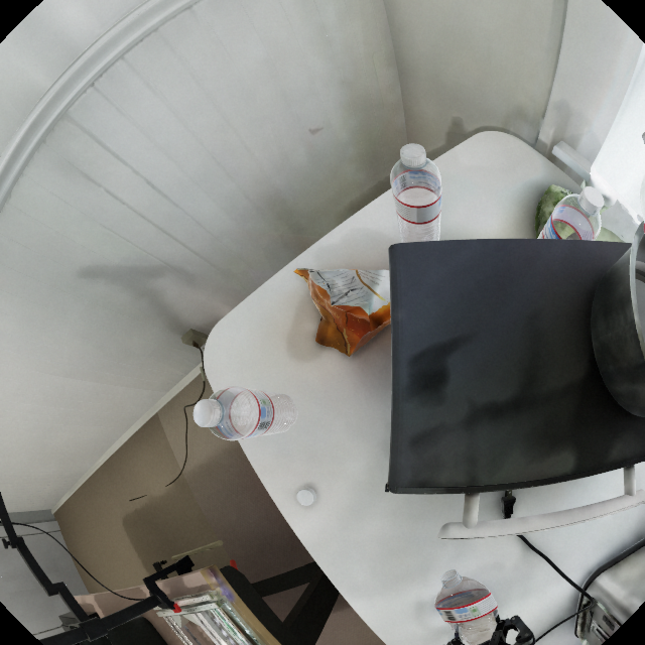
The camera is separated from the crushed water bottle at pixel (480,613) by 9 in.
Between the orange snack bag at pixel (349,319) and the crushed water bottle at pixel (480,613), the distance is 19 in.
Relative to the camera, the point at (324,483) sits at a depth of 15 in.
